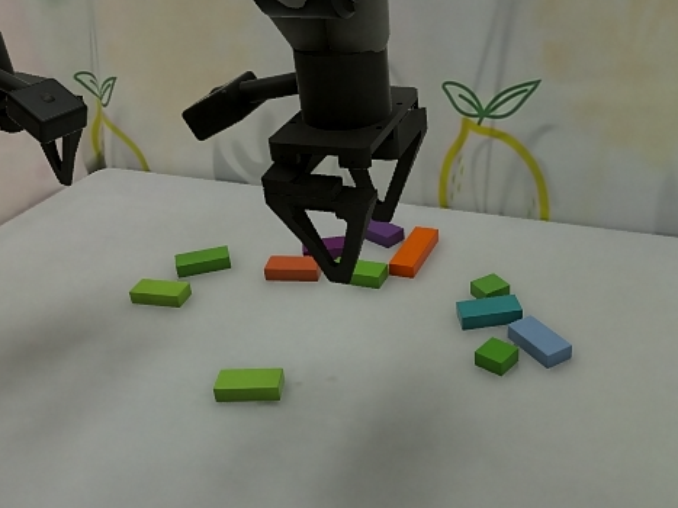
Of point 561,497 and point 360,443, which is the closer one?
point 561,497

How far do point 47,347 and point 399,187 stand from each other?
41.4 cm

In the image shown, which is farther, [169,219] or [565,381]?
[169,219]

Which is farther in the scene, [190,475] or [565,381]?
[565,381]

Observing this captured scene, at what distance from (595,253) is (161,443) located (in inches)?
19.05

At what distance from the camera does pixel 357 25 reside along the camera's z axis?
43.1 cm

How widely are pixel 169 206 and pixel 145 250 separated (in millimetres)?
116

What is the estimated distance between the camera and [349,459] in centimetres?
59.3

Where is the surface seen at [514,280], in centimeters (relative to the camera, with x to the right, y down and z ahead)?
(18.2, 2.8, 78.9)

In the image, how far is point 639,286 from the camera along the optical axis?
75.6 centimetres

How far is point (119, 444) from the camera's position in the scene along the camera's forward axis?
638 mm

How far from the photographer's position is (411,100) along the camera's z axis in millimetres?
506

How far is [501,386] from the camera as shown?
0.647 m

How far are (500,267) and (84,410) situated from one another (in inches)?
16.82

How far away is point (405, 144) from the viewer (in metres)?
0.503

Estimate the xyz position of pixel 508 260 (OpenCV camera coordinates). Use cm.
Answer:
(18.4, 0.7, 82.6)

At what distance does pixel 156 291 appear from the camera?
0.816 m
